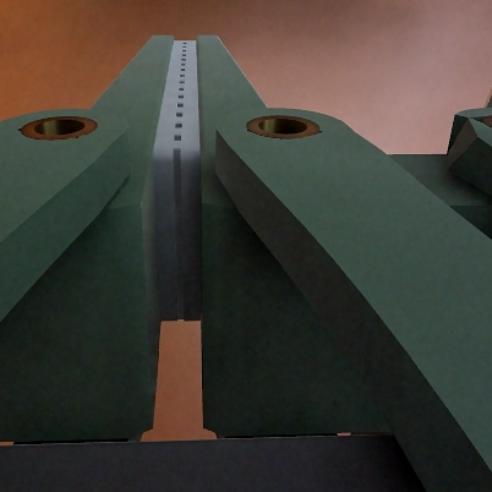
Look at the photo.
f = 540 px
[request] Required end-effector translation to the spot at pixel <345, 105>?
(a) 6.1 cm right, 2.9 cm up, 8.8 cm forward (b) 6.1 cm left, 2.9 cm down, 8.8 cm forward (c) 6.1 cm right, 2.9 cm down, 8.8 cm forward (d) 6.1 cm left, 2.9 cm up, 8.8 cm forward
[reply] c
[request] Distance from the end of the fingers to the spot at pixel <191, 359>, please.
(a) 10.3 cm (b) 28.6 cm (c) 17.2 cm (d) 47.7 cm
[reply] a
[request] pointing line of jaws within 3 cm of the spot at pixel <53, 20>
(a) No (b) Yes
[reply] a
[request] depth from camera for the spot at pixel <53, 20>
(a) 35.2 cm (b) 21.9 cm
[reply] b
